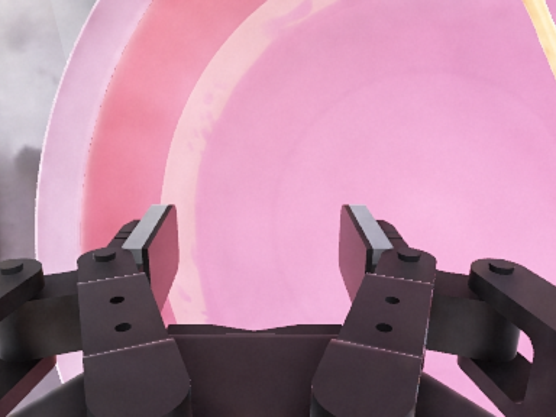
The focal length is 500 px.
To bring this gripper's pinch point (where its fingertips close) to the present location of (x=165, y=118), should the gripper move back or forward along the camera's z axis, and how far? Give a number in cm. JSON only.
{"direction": "forward", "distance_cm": 17.4}

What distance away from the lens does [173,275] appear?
5.89 inches

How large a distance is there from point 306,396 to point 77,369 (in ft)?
0.801

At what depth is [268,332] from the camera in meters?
0.087

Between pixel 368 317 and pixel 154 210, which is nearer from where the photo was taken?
pixel 368 317

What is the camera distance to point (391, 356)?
0.215 ft

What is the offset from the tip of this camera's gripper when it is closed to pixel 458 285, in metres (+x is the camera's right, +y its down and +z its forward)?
(0.046, 0.008, -0.043)

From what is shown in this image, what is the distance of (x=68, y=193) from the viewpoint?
0.886 feet

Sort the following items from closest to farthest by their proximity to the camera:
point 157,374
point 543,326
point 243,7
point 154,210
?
point 157,374 → point 543,326 → point 154,210 → point 243,7

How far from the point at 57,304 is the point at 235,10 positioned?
0.266m

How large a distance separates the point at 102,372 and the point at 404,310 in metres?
0.047

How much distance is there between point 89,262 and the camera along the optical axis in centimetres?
10.8

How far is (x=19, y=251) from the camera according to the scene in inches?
16.58

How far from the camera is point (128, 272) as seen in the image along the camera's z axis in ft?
0.341

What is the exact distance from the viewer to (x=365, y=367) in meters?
0.063

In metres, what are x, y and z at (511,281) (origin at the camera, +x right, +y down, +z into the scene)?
(0.047, 0.015, 0.103)

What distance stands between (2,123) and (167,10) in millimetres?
221

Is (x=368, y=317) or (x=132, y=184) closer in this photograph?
(x=368, y=317)

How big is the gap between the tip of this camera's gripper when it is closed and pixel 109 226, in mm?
171

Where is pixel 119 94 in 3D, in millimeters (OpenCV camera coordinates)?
(-89, -64, 279)

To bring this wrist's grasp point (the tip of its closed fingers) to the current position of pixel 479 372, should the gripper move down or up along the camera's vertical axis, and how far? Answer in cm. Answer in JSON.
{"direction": "down", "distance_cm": 2.6}

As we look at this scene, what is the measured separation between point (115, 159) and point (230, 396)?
9.70 inches

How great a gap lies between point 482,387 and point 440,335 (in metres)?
0.013

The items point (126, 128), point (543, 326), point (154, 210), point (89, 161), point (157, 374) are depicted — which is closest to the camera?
point (157, 374)

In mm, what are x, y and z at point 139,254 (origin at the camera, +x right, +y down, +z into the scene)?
(-33, 11, 119)

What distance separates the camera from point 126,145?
300mm
